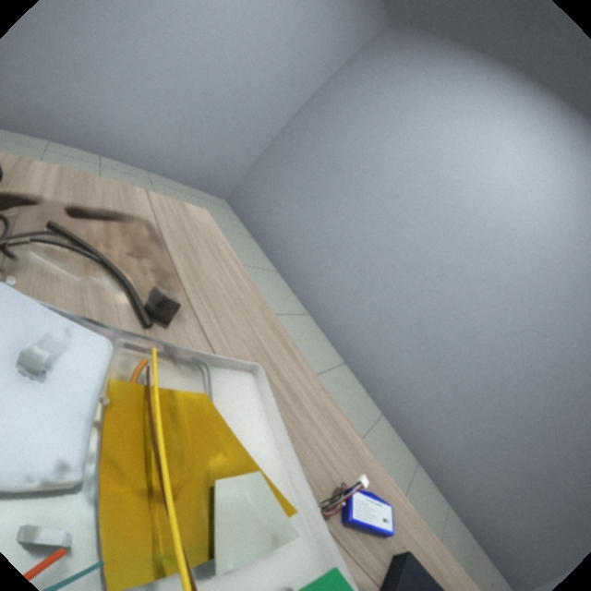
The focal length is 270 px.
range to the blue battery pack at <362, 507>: 19.2 centimetres
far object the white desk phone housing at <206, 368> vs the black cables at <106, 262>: the black cables
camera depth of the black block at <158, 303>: 21.1 centimetres
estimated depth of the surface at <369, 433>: 122.3 centimetres
